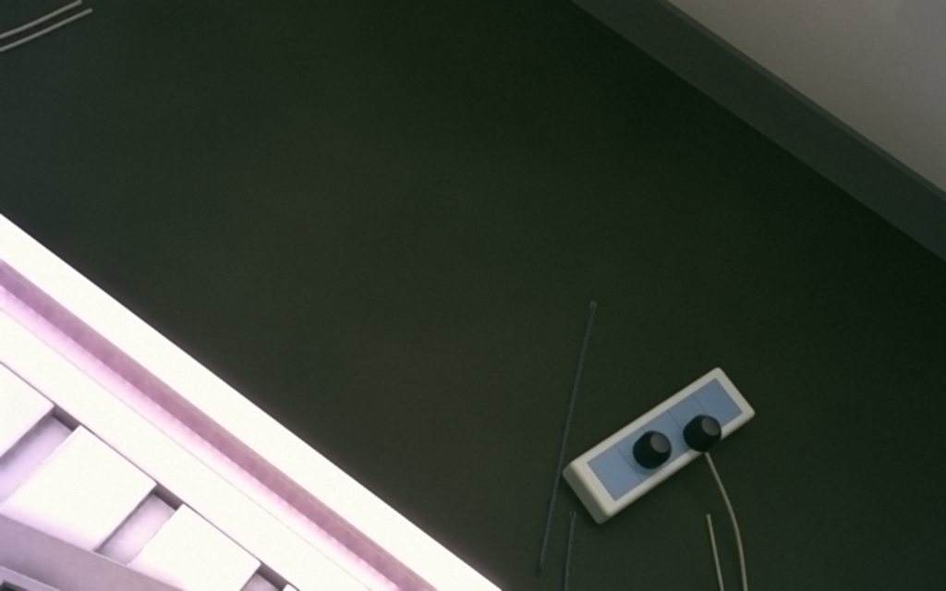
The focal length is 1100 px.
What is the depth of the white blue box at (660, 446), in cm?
128.6
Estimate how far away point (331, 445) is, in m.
1.220
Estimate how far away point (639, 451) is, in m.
1.257
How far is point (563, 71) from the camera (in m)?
1.598
